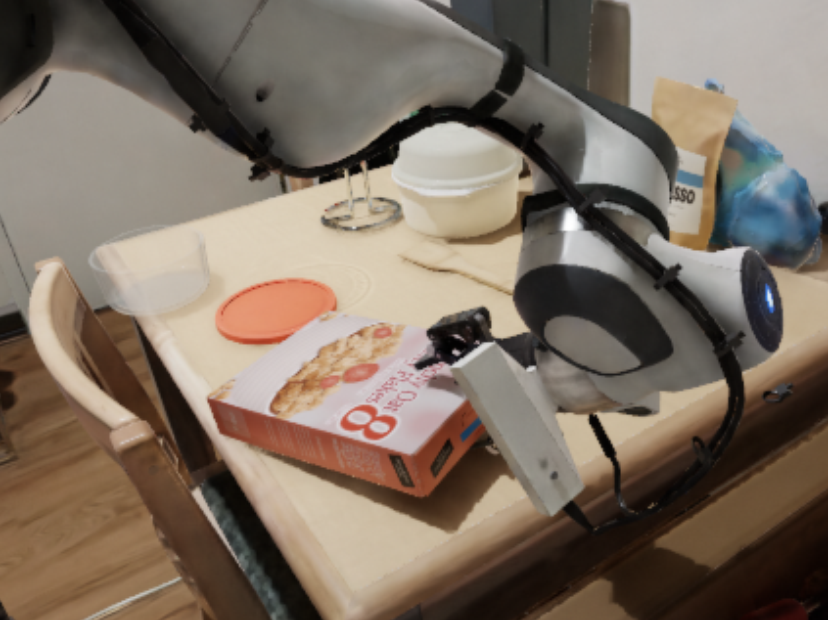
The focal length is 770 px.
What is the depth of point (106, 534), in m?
1.767
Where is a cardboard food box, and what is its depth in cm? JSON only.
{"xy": [355, 427], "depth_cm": 69.8}
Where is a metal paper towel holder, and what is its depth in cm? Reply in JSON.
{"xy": [327, 223], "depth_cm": 124.8}
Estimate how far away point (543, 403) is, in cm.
58.8
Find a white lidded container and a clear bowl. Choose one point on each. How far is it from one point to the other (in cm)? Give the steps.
White lidded container: at (423, 218), depth ≈ 118.0 cm
Clear bowl: at (155, 257), depth ≈ 113.5 cm
Offset across the image ≈ 39.6 cm
Depth offset = 118.0 − 113.5 = 4.5 cm
Straight-line distance = √(offset across the image² + depth offset²) = √(39.6² + 4.5²) = 39.9 cm
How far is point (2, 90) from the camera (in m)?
0.321
